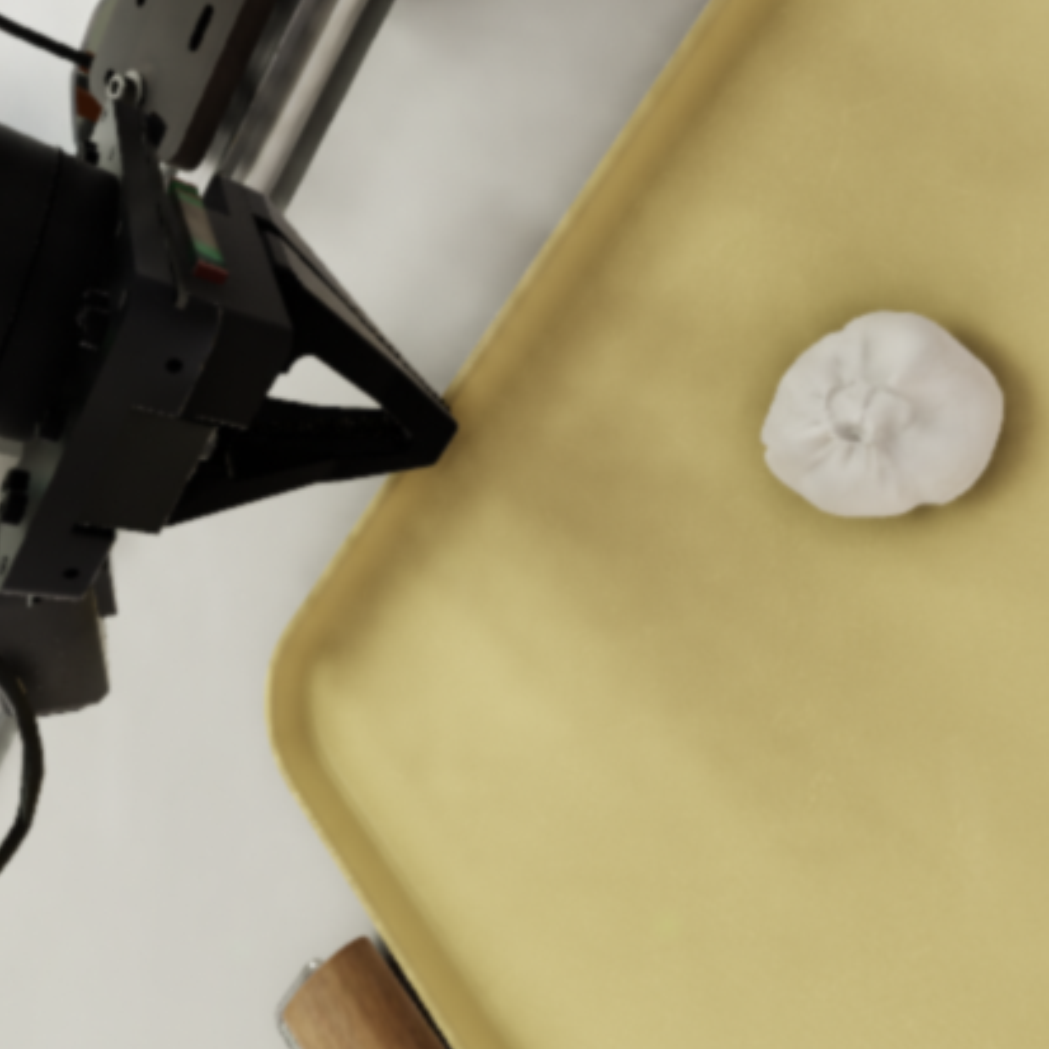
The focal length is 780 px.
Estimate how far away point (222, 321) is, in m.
0.124
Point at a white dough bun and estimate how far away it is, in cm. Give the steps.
Location: (908, 402)
Endpoints: (806, 500), (961, 345)
Size in the image = sqrt((961 - 806)^2 + (500 - 345)^2) = 219 px
True size ≈ 4.0 cm
Distance from the camera = focal length * true size / size in the image = 780 * 4.0 / 219 = 14.2 cm
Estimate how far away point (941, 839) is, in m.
0.160
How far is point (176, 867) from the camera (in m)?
0.298
